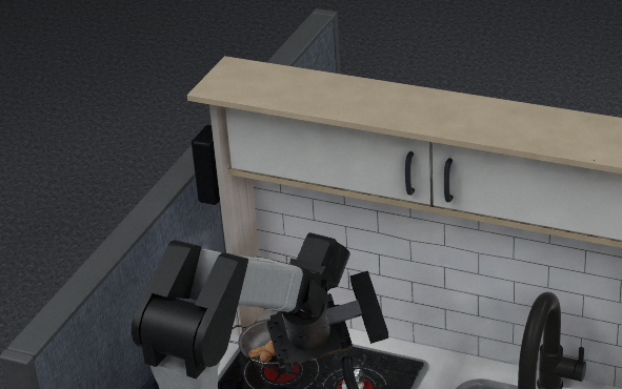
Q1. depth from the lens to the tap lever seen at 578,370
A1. approx. 2.06 metres

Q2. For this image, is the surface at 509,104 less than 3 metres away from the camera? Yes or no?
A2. yes

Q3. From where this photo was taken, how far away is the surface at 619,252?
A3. approx. 1.97 metres

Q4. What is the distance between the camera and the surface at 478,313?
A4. approx. 2.12 metres

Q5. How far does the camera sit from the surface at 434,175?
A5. approx. 1.95 metres

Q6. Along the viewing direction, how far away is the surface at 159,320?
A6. approx. 1.60 metres

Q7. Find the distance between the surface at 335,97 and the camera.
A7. approx. 1.95 metres

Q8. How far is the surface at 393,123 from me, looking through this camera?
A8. approx. 1.89 metres

